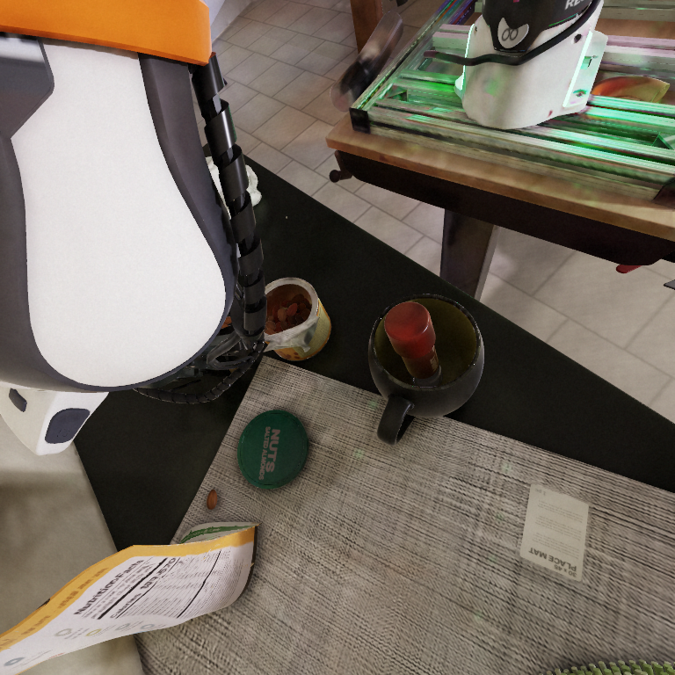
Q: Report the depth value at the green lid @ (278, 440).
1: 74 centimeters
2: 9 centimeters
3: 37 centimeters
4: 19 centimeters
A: 3
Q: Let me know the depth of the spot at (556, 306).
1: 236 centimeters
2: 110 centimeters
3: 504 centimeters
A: 2
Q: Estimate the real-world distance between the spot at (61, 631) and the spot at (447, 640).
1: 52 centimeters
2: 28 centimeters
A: 2
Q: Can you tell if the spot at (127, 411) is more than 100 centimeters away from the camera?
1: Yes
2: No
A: 2
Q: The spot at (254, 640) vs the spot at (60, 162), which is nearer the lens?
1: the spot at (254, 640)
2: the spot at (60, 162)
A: 2
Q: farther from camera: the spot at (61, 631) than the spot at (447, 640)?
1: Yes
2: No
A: 2
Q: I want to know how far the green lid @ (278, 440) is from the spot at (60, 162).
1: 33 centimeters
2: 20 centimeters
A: 1
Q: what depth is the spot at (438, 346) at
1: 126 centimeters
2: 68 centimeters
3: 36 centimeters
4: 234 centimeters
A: 3
